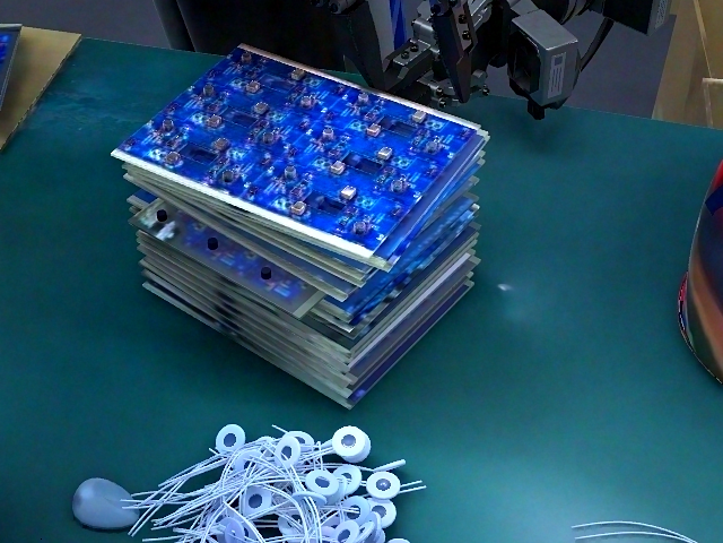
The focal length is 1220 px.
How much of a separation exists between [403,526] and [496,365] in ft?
0.41

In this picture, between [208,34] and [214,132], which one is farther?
[208,34]

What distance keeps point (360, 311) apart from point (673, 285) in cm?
22.5

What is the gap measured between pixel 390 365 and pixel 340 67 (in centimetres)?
55.4

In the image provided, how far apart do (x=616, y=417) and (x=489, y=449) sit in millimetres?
77

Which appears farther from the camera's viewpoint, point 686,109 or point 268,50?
point 686,109

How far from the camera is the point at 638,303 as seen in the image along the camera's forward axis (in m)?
0.76

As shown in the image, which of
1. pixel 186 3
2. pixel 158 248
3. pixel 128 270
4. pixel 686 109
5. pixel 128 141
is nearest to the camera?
pixel 128 141

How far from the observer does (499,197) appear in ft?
2.74

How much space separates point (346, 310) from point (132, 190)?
24.9cm

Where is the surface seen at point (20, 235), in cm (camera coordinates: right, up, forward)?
(-22.6, 2.4, 81.0)

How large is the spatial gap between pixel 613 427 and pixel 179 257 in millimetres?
272

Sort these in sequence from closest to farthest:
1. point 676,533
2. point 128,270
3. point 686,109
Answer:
1. point 676,533
2. point 128,270
3. point 686,109

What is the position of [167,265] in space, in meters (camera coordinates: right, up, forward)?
(-0.118, 0.004, 0.743)

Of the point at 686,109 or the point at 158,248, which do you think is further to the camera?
the point at 686,109

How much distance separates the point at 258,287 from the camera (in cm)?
66.2

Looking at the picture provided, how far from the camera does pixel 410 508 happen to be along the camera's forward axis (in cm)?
65.3

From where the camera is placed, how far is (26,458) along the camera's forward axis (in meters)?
0.68

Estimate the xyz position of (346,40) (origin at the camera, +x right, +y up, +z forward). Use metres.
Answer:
(-0.009, 0.138, 0.732)

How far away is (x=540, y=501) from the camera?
0.66m

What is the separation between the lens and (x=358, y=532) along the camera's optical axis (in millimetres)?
611

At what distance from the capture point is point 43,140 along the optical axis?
34.79 inches

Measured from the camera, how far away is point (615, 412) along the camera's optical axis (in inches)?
27.56
